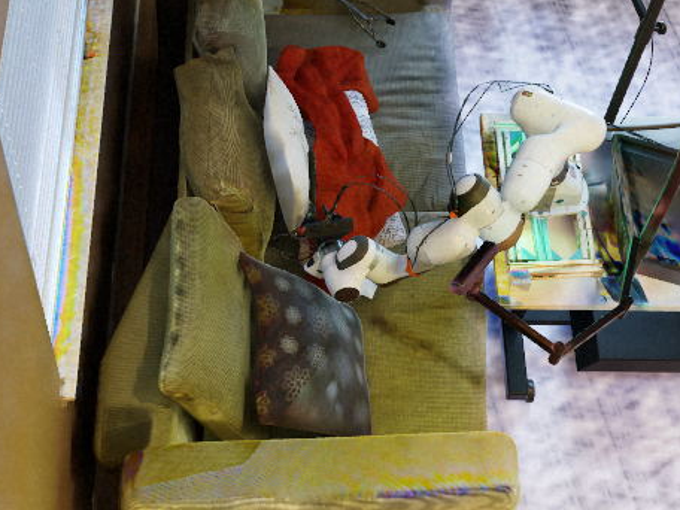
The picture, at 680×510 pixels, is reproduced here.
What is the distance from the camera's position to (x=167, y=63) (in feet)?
14.441

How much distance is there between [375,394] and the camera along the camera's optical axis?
369.1cm

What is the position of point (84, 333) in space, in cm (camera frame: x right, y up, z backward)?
(-69.9, -21.4, -358.5)

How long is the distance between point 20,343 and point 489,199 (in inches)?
47.99

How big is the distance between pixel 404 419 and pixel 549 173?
85.3 centimetres

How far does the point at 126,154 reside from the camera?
15.052 ft

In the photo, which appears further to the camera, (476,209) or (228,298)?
(228,298)

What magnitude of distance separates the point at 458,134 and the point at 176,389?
1434 mm

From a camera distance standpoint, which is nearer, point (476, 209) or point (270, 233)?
point (476, 209)

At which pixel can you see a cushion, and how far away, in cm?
(234, 29), 381.4 cm

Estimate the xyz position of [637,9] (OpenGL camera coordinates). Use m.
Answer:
(0.800, 0.659, -3.492)

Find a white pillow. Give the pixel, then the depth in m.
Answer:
[294,175], 3.581 m

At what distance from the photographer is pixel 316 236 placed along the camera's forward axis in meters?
3.530

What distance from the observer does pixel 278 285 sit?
11.471 feet

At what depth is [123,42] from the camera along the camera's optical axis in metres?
4.445

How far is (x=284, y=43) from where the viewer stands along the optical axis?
4333 millimetres

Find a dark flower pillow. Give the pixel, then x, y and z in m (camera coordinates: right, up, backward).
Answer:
[296, 389], at (-0.113, -0.345, -3.361)

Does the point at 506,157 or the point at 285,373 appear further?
the point at 506,157

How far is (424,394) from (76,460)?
96.8 cm

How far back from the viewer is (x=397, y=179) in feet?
13.399
